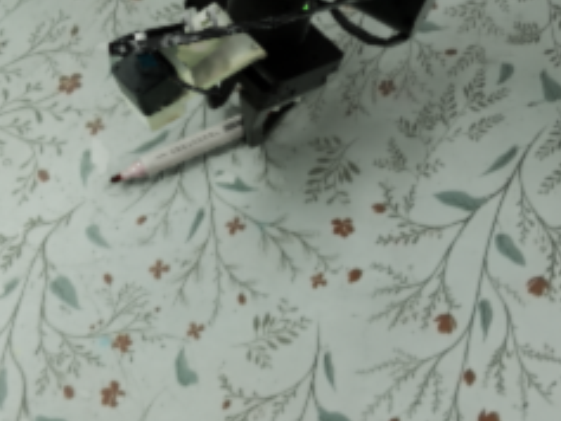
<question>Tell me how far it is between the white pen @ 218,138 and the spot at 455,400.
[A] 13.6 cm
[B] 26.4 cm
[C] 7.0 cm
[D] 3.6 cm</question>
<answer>[B] 26.4 cm</answer>
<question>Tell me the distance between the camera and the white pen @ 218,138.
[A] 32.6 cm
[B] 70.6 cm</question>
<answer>[B] 70.6 cm</answer>
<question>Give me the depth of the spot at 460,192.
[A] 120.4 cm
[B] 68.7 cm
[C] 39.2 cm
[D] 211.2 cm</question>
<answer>[B] 68.7 cm</answer>
